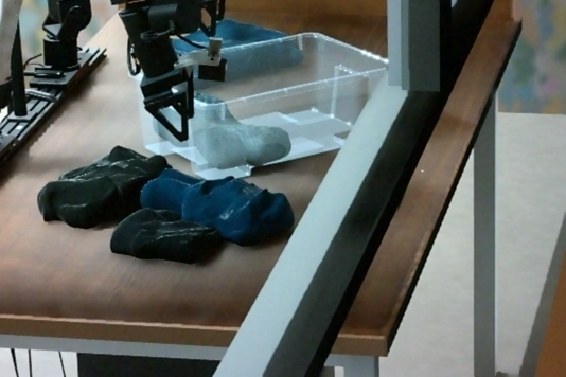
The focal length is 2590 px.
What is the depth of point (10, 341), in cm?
373.4
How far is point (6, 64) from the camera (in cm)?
415.7
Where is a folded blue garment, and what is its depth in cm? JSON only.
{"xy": [216, 207], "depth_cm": 394.6}
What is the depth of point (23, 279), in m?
3.81
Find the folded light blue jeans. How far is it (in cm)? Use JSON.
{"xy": [272, 150], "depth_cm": 422.6}
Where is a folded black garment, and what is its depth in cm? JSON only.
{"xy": [135, 169], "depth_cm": 408.1}
